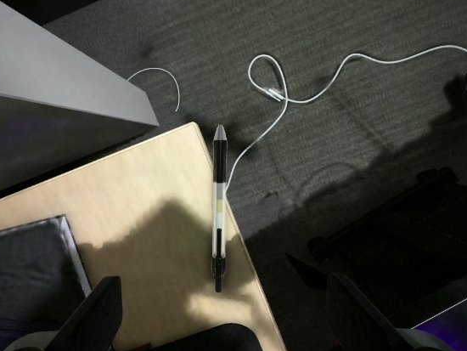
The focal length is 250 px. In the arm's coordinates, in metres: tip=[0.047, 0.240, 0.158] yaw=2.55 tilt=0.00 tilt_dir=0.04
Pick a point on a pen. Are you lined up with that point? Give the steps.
Pen: at (220, 204)
Where the gripper would land: (221, 219)
Offset right in the image ≈ 0.000 m
Offset up in the image ≈ 0.013 m
Image right, in the arm's axes = (cos(yaw), sin(yaw)) = (cos(2.55), sin(2.55)) = (-0.830, 0.558)
Image up, in the arm's axes = (-sin(yaw), cos(yaw)) = (-0.558, -0.830)
Move = offset right × image right + offset up × image up = 0.000 × (-0.830, 0.558) + 0.013 × (-0.558, -0.830) = (-0.007, -0.011) m
New position = tip + move = (0.047, 0.240) + (-0.007, -0.011) = (0.040, 0.229) m
Length of the move = √((-0.007)² + (-0.011)²) = 0.013 m
Lined up (within 0.02 m)? 0.013 < 0.02, so yes
